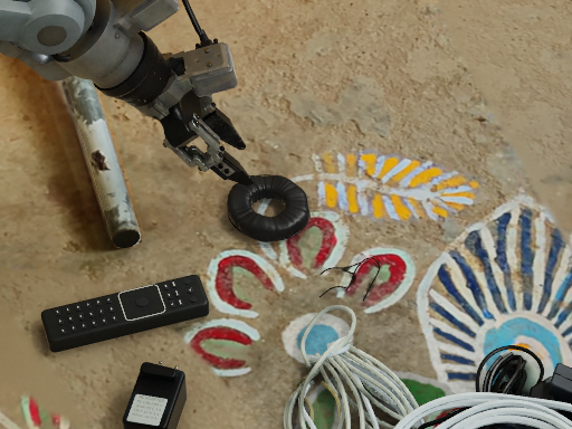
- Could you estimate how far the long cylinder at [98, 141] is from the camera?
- Approximately 1.85 m.
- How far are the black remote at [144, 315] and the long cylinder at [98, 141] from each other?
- Approximately 0.23 m.
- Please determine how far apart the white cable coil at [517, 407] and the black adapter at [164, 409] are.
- Approximately 0.32 m.
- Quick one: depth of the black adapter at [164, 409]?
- Approximately 1.60 m.
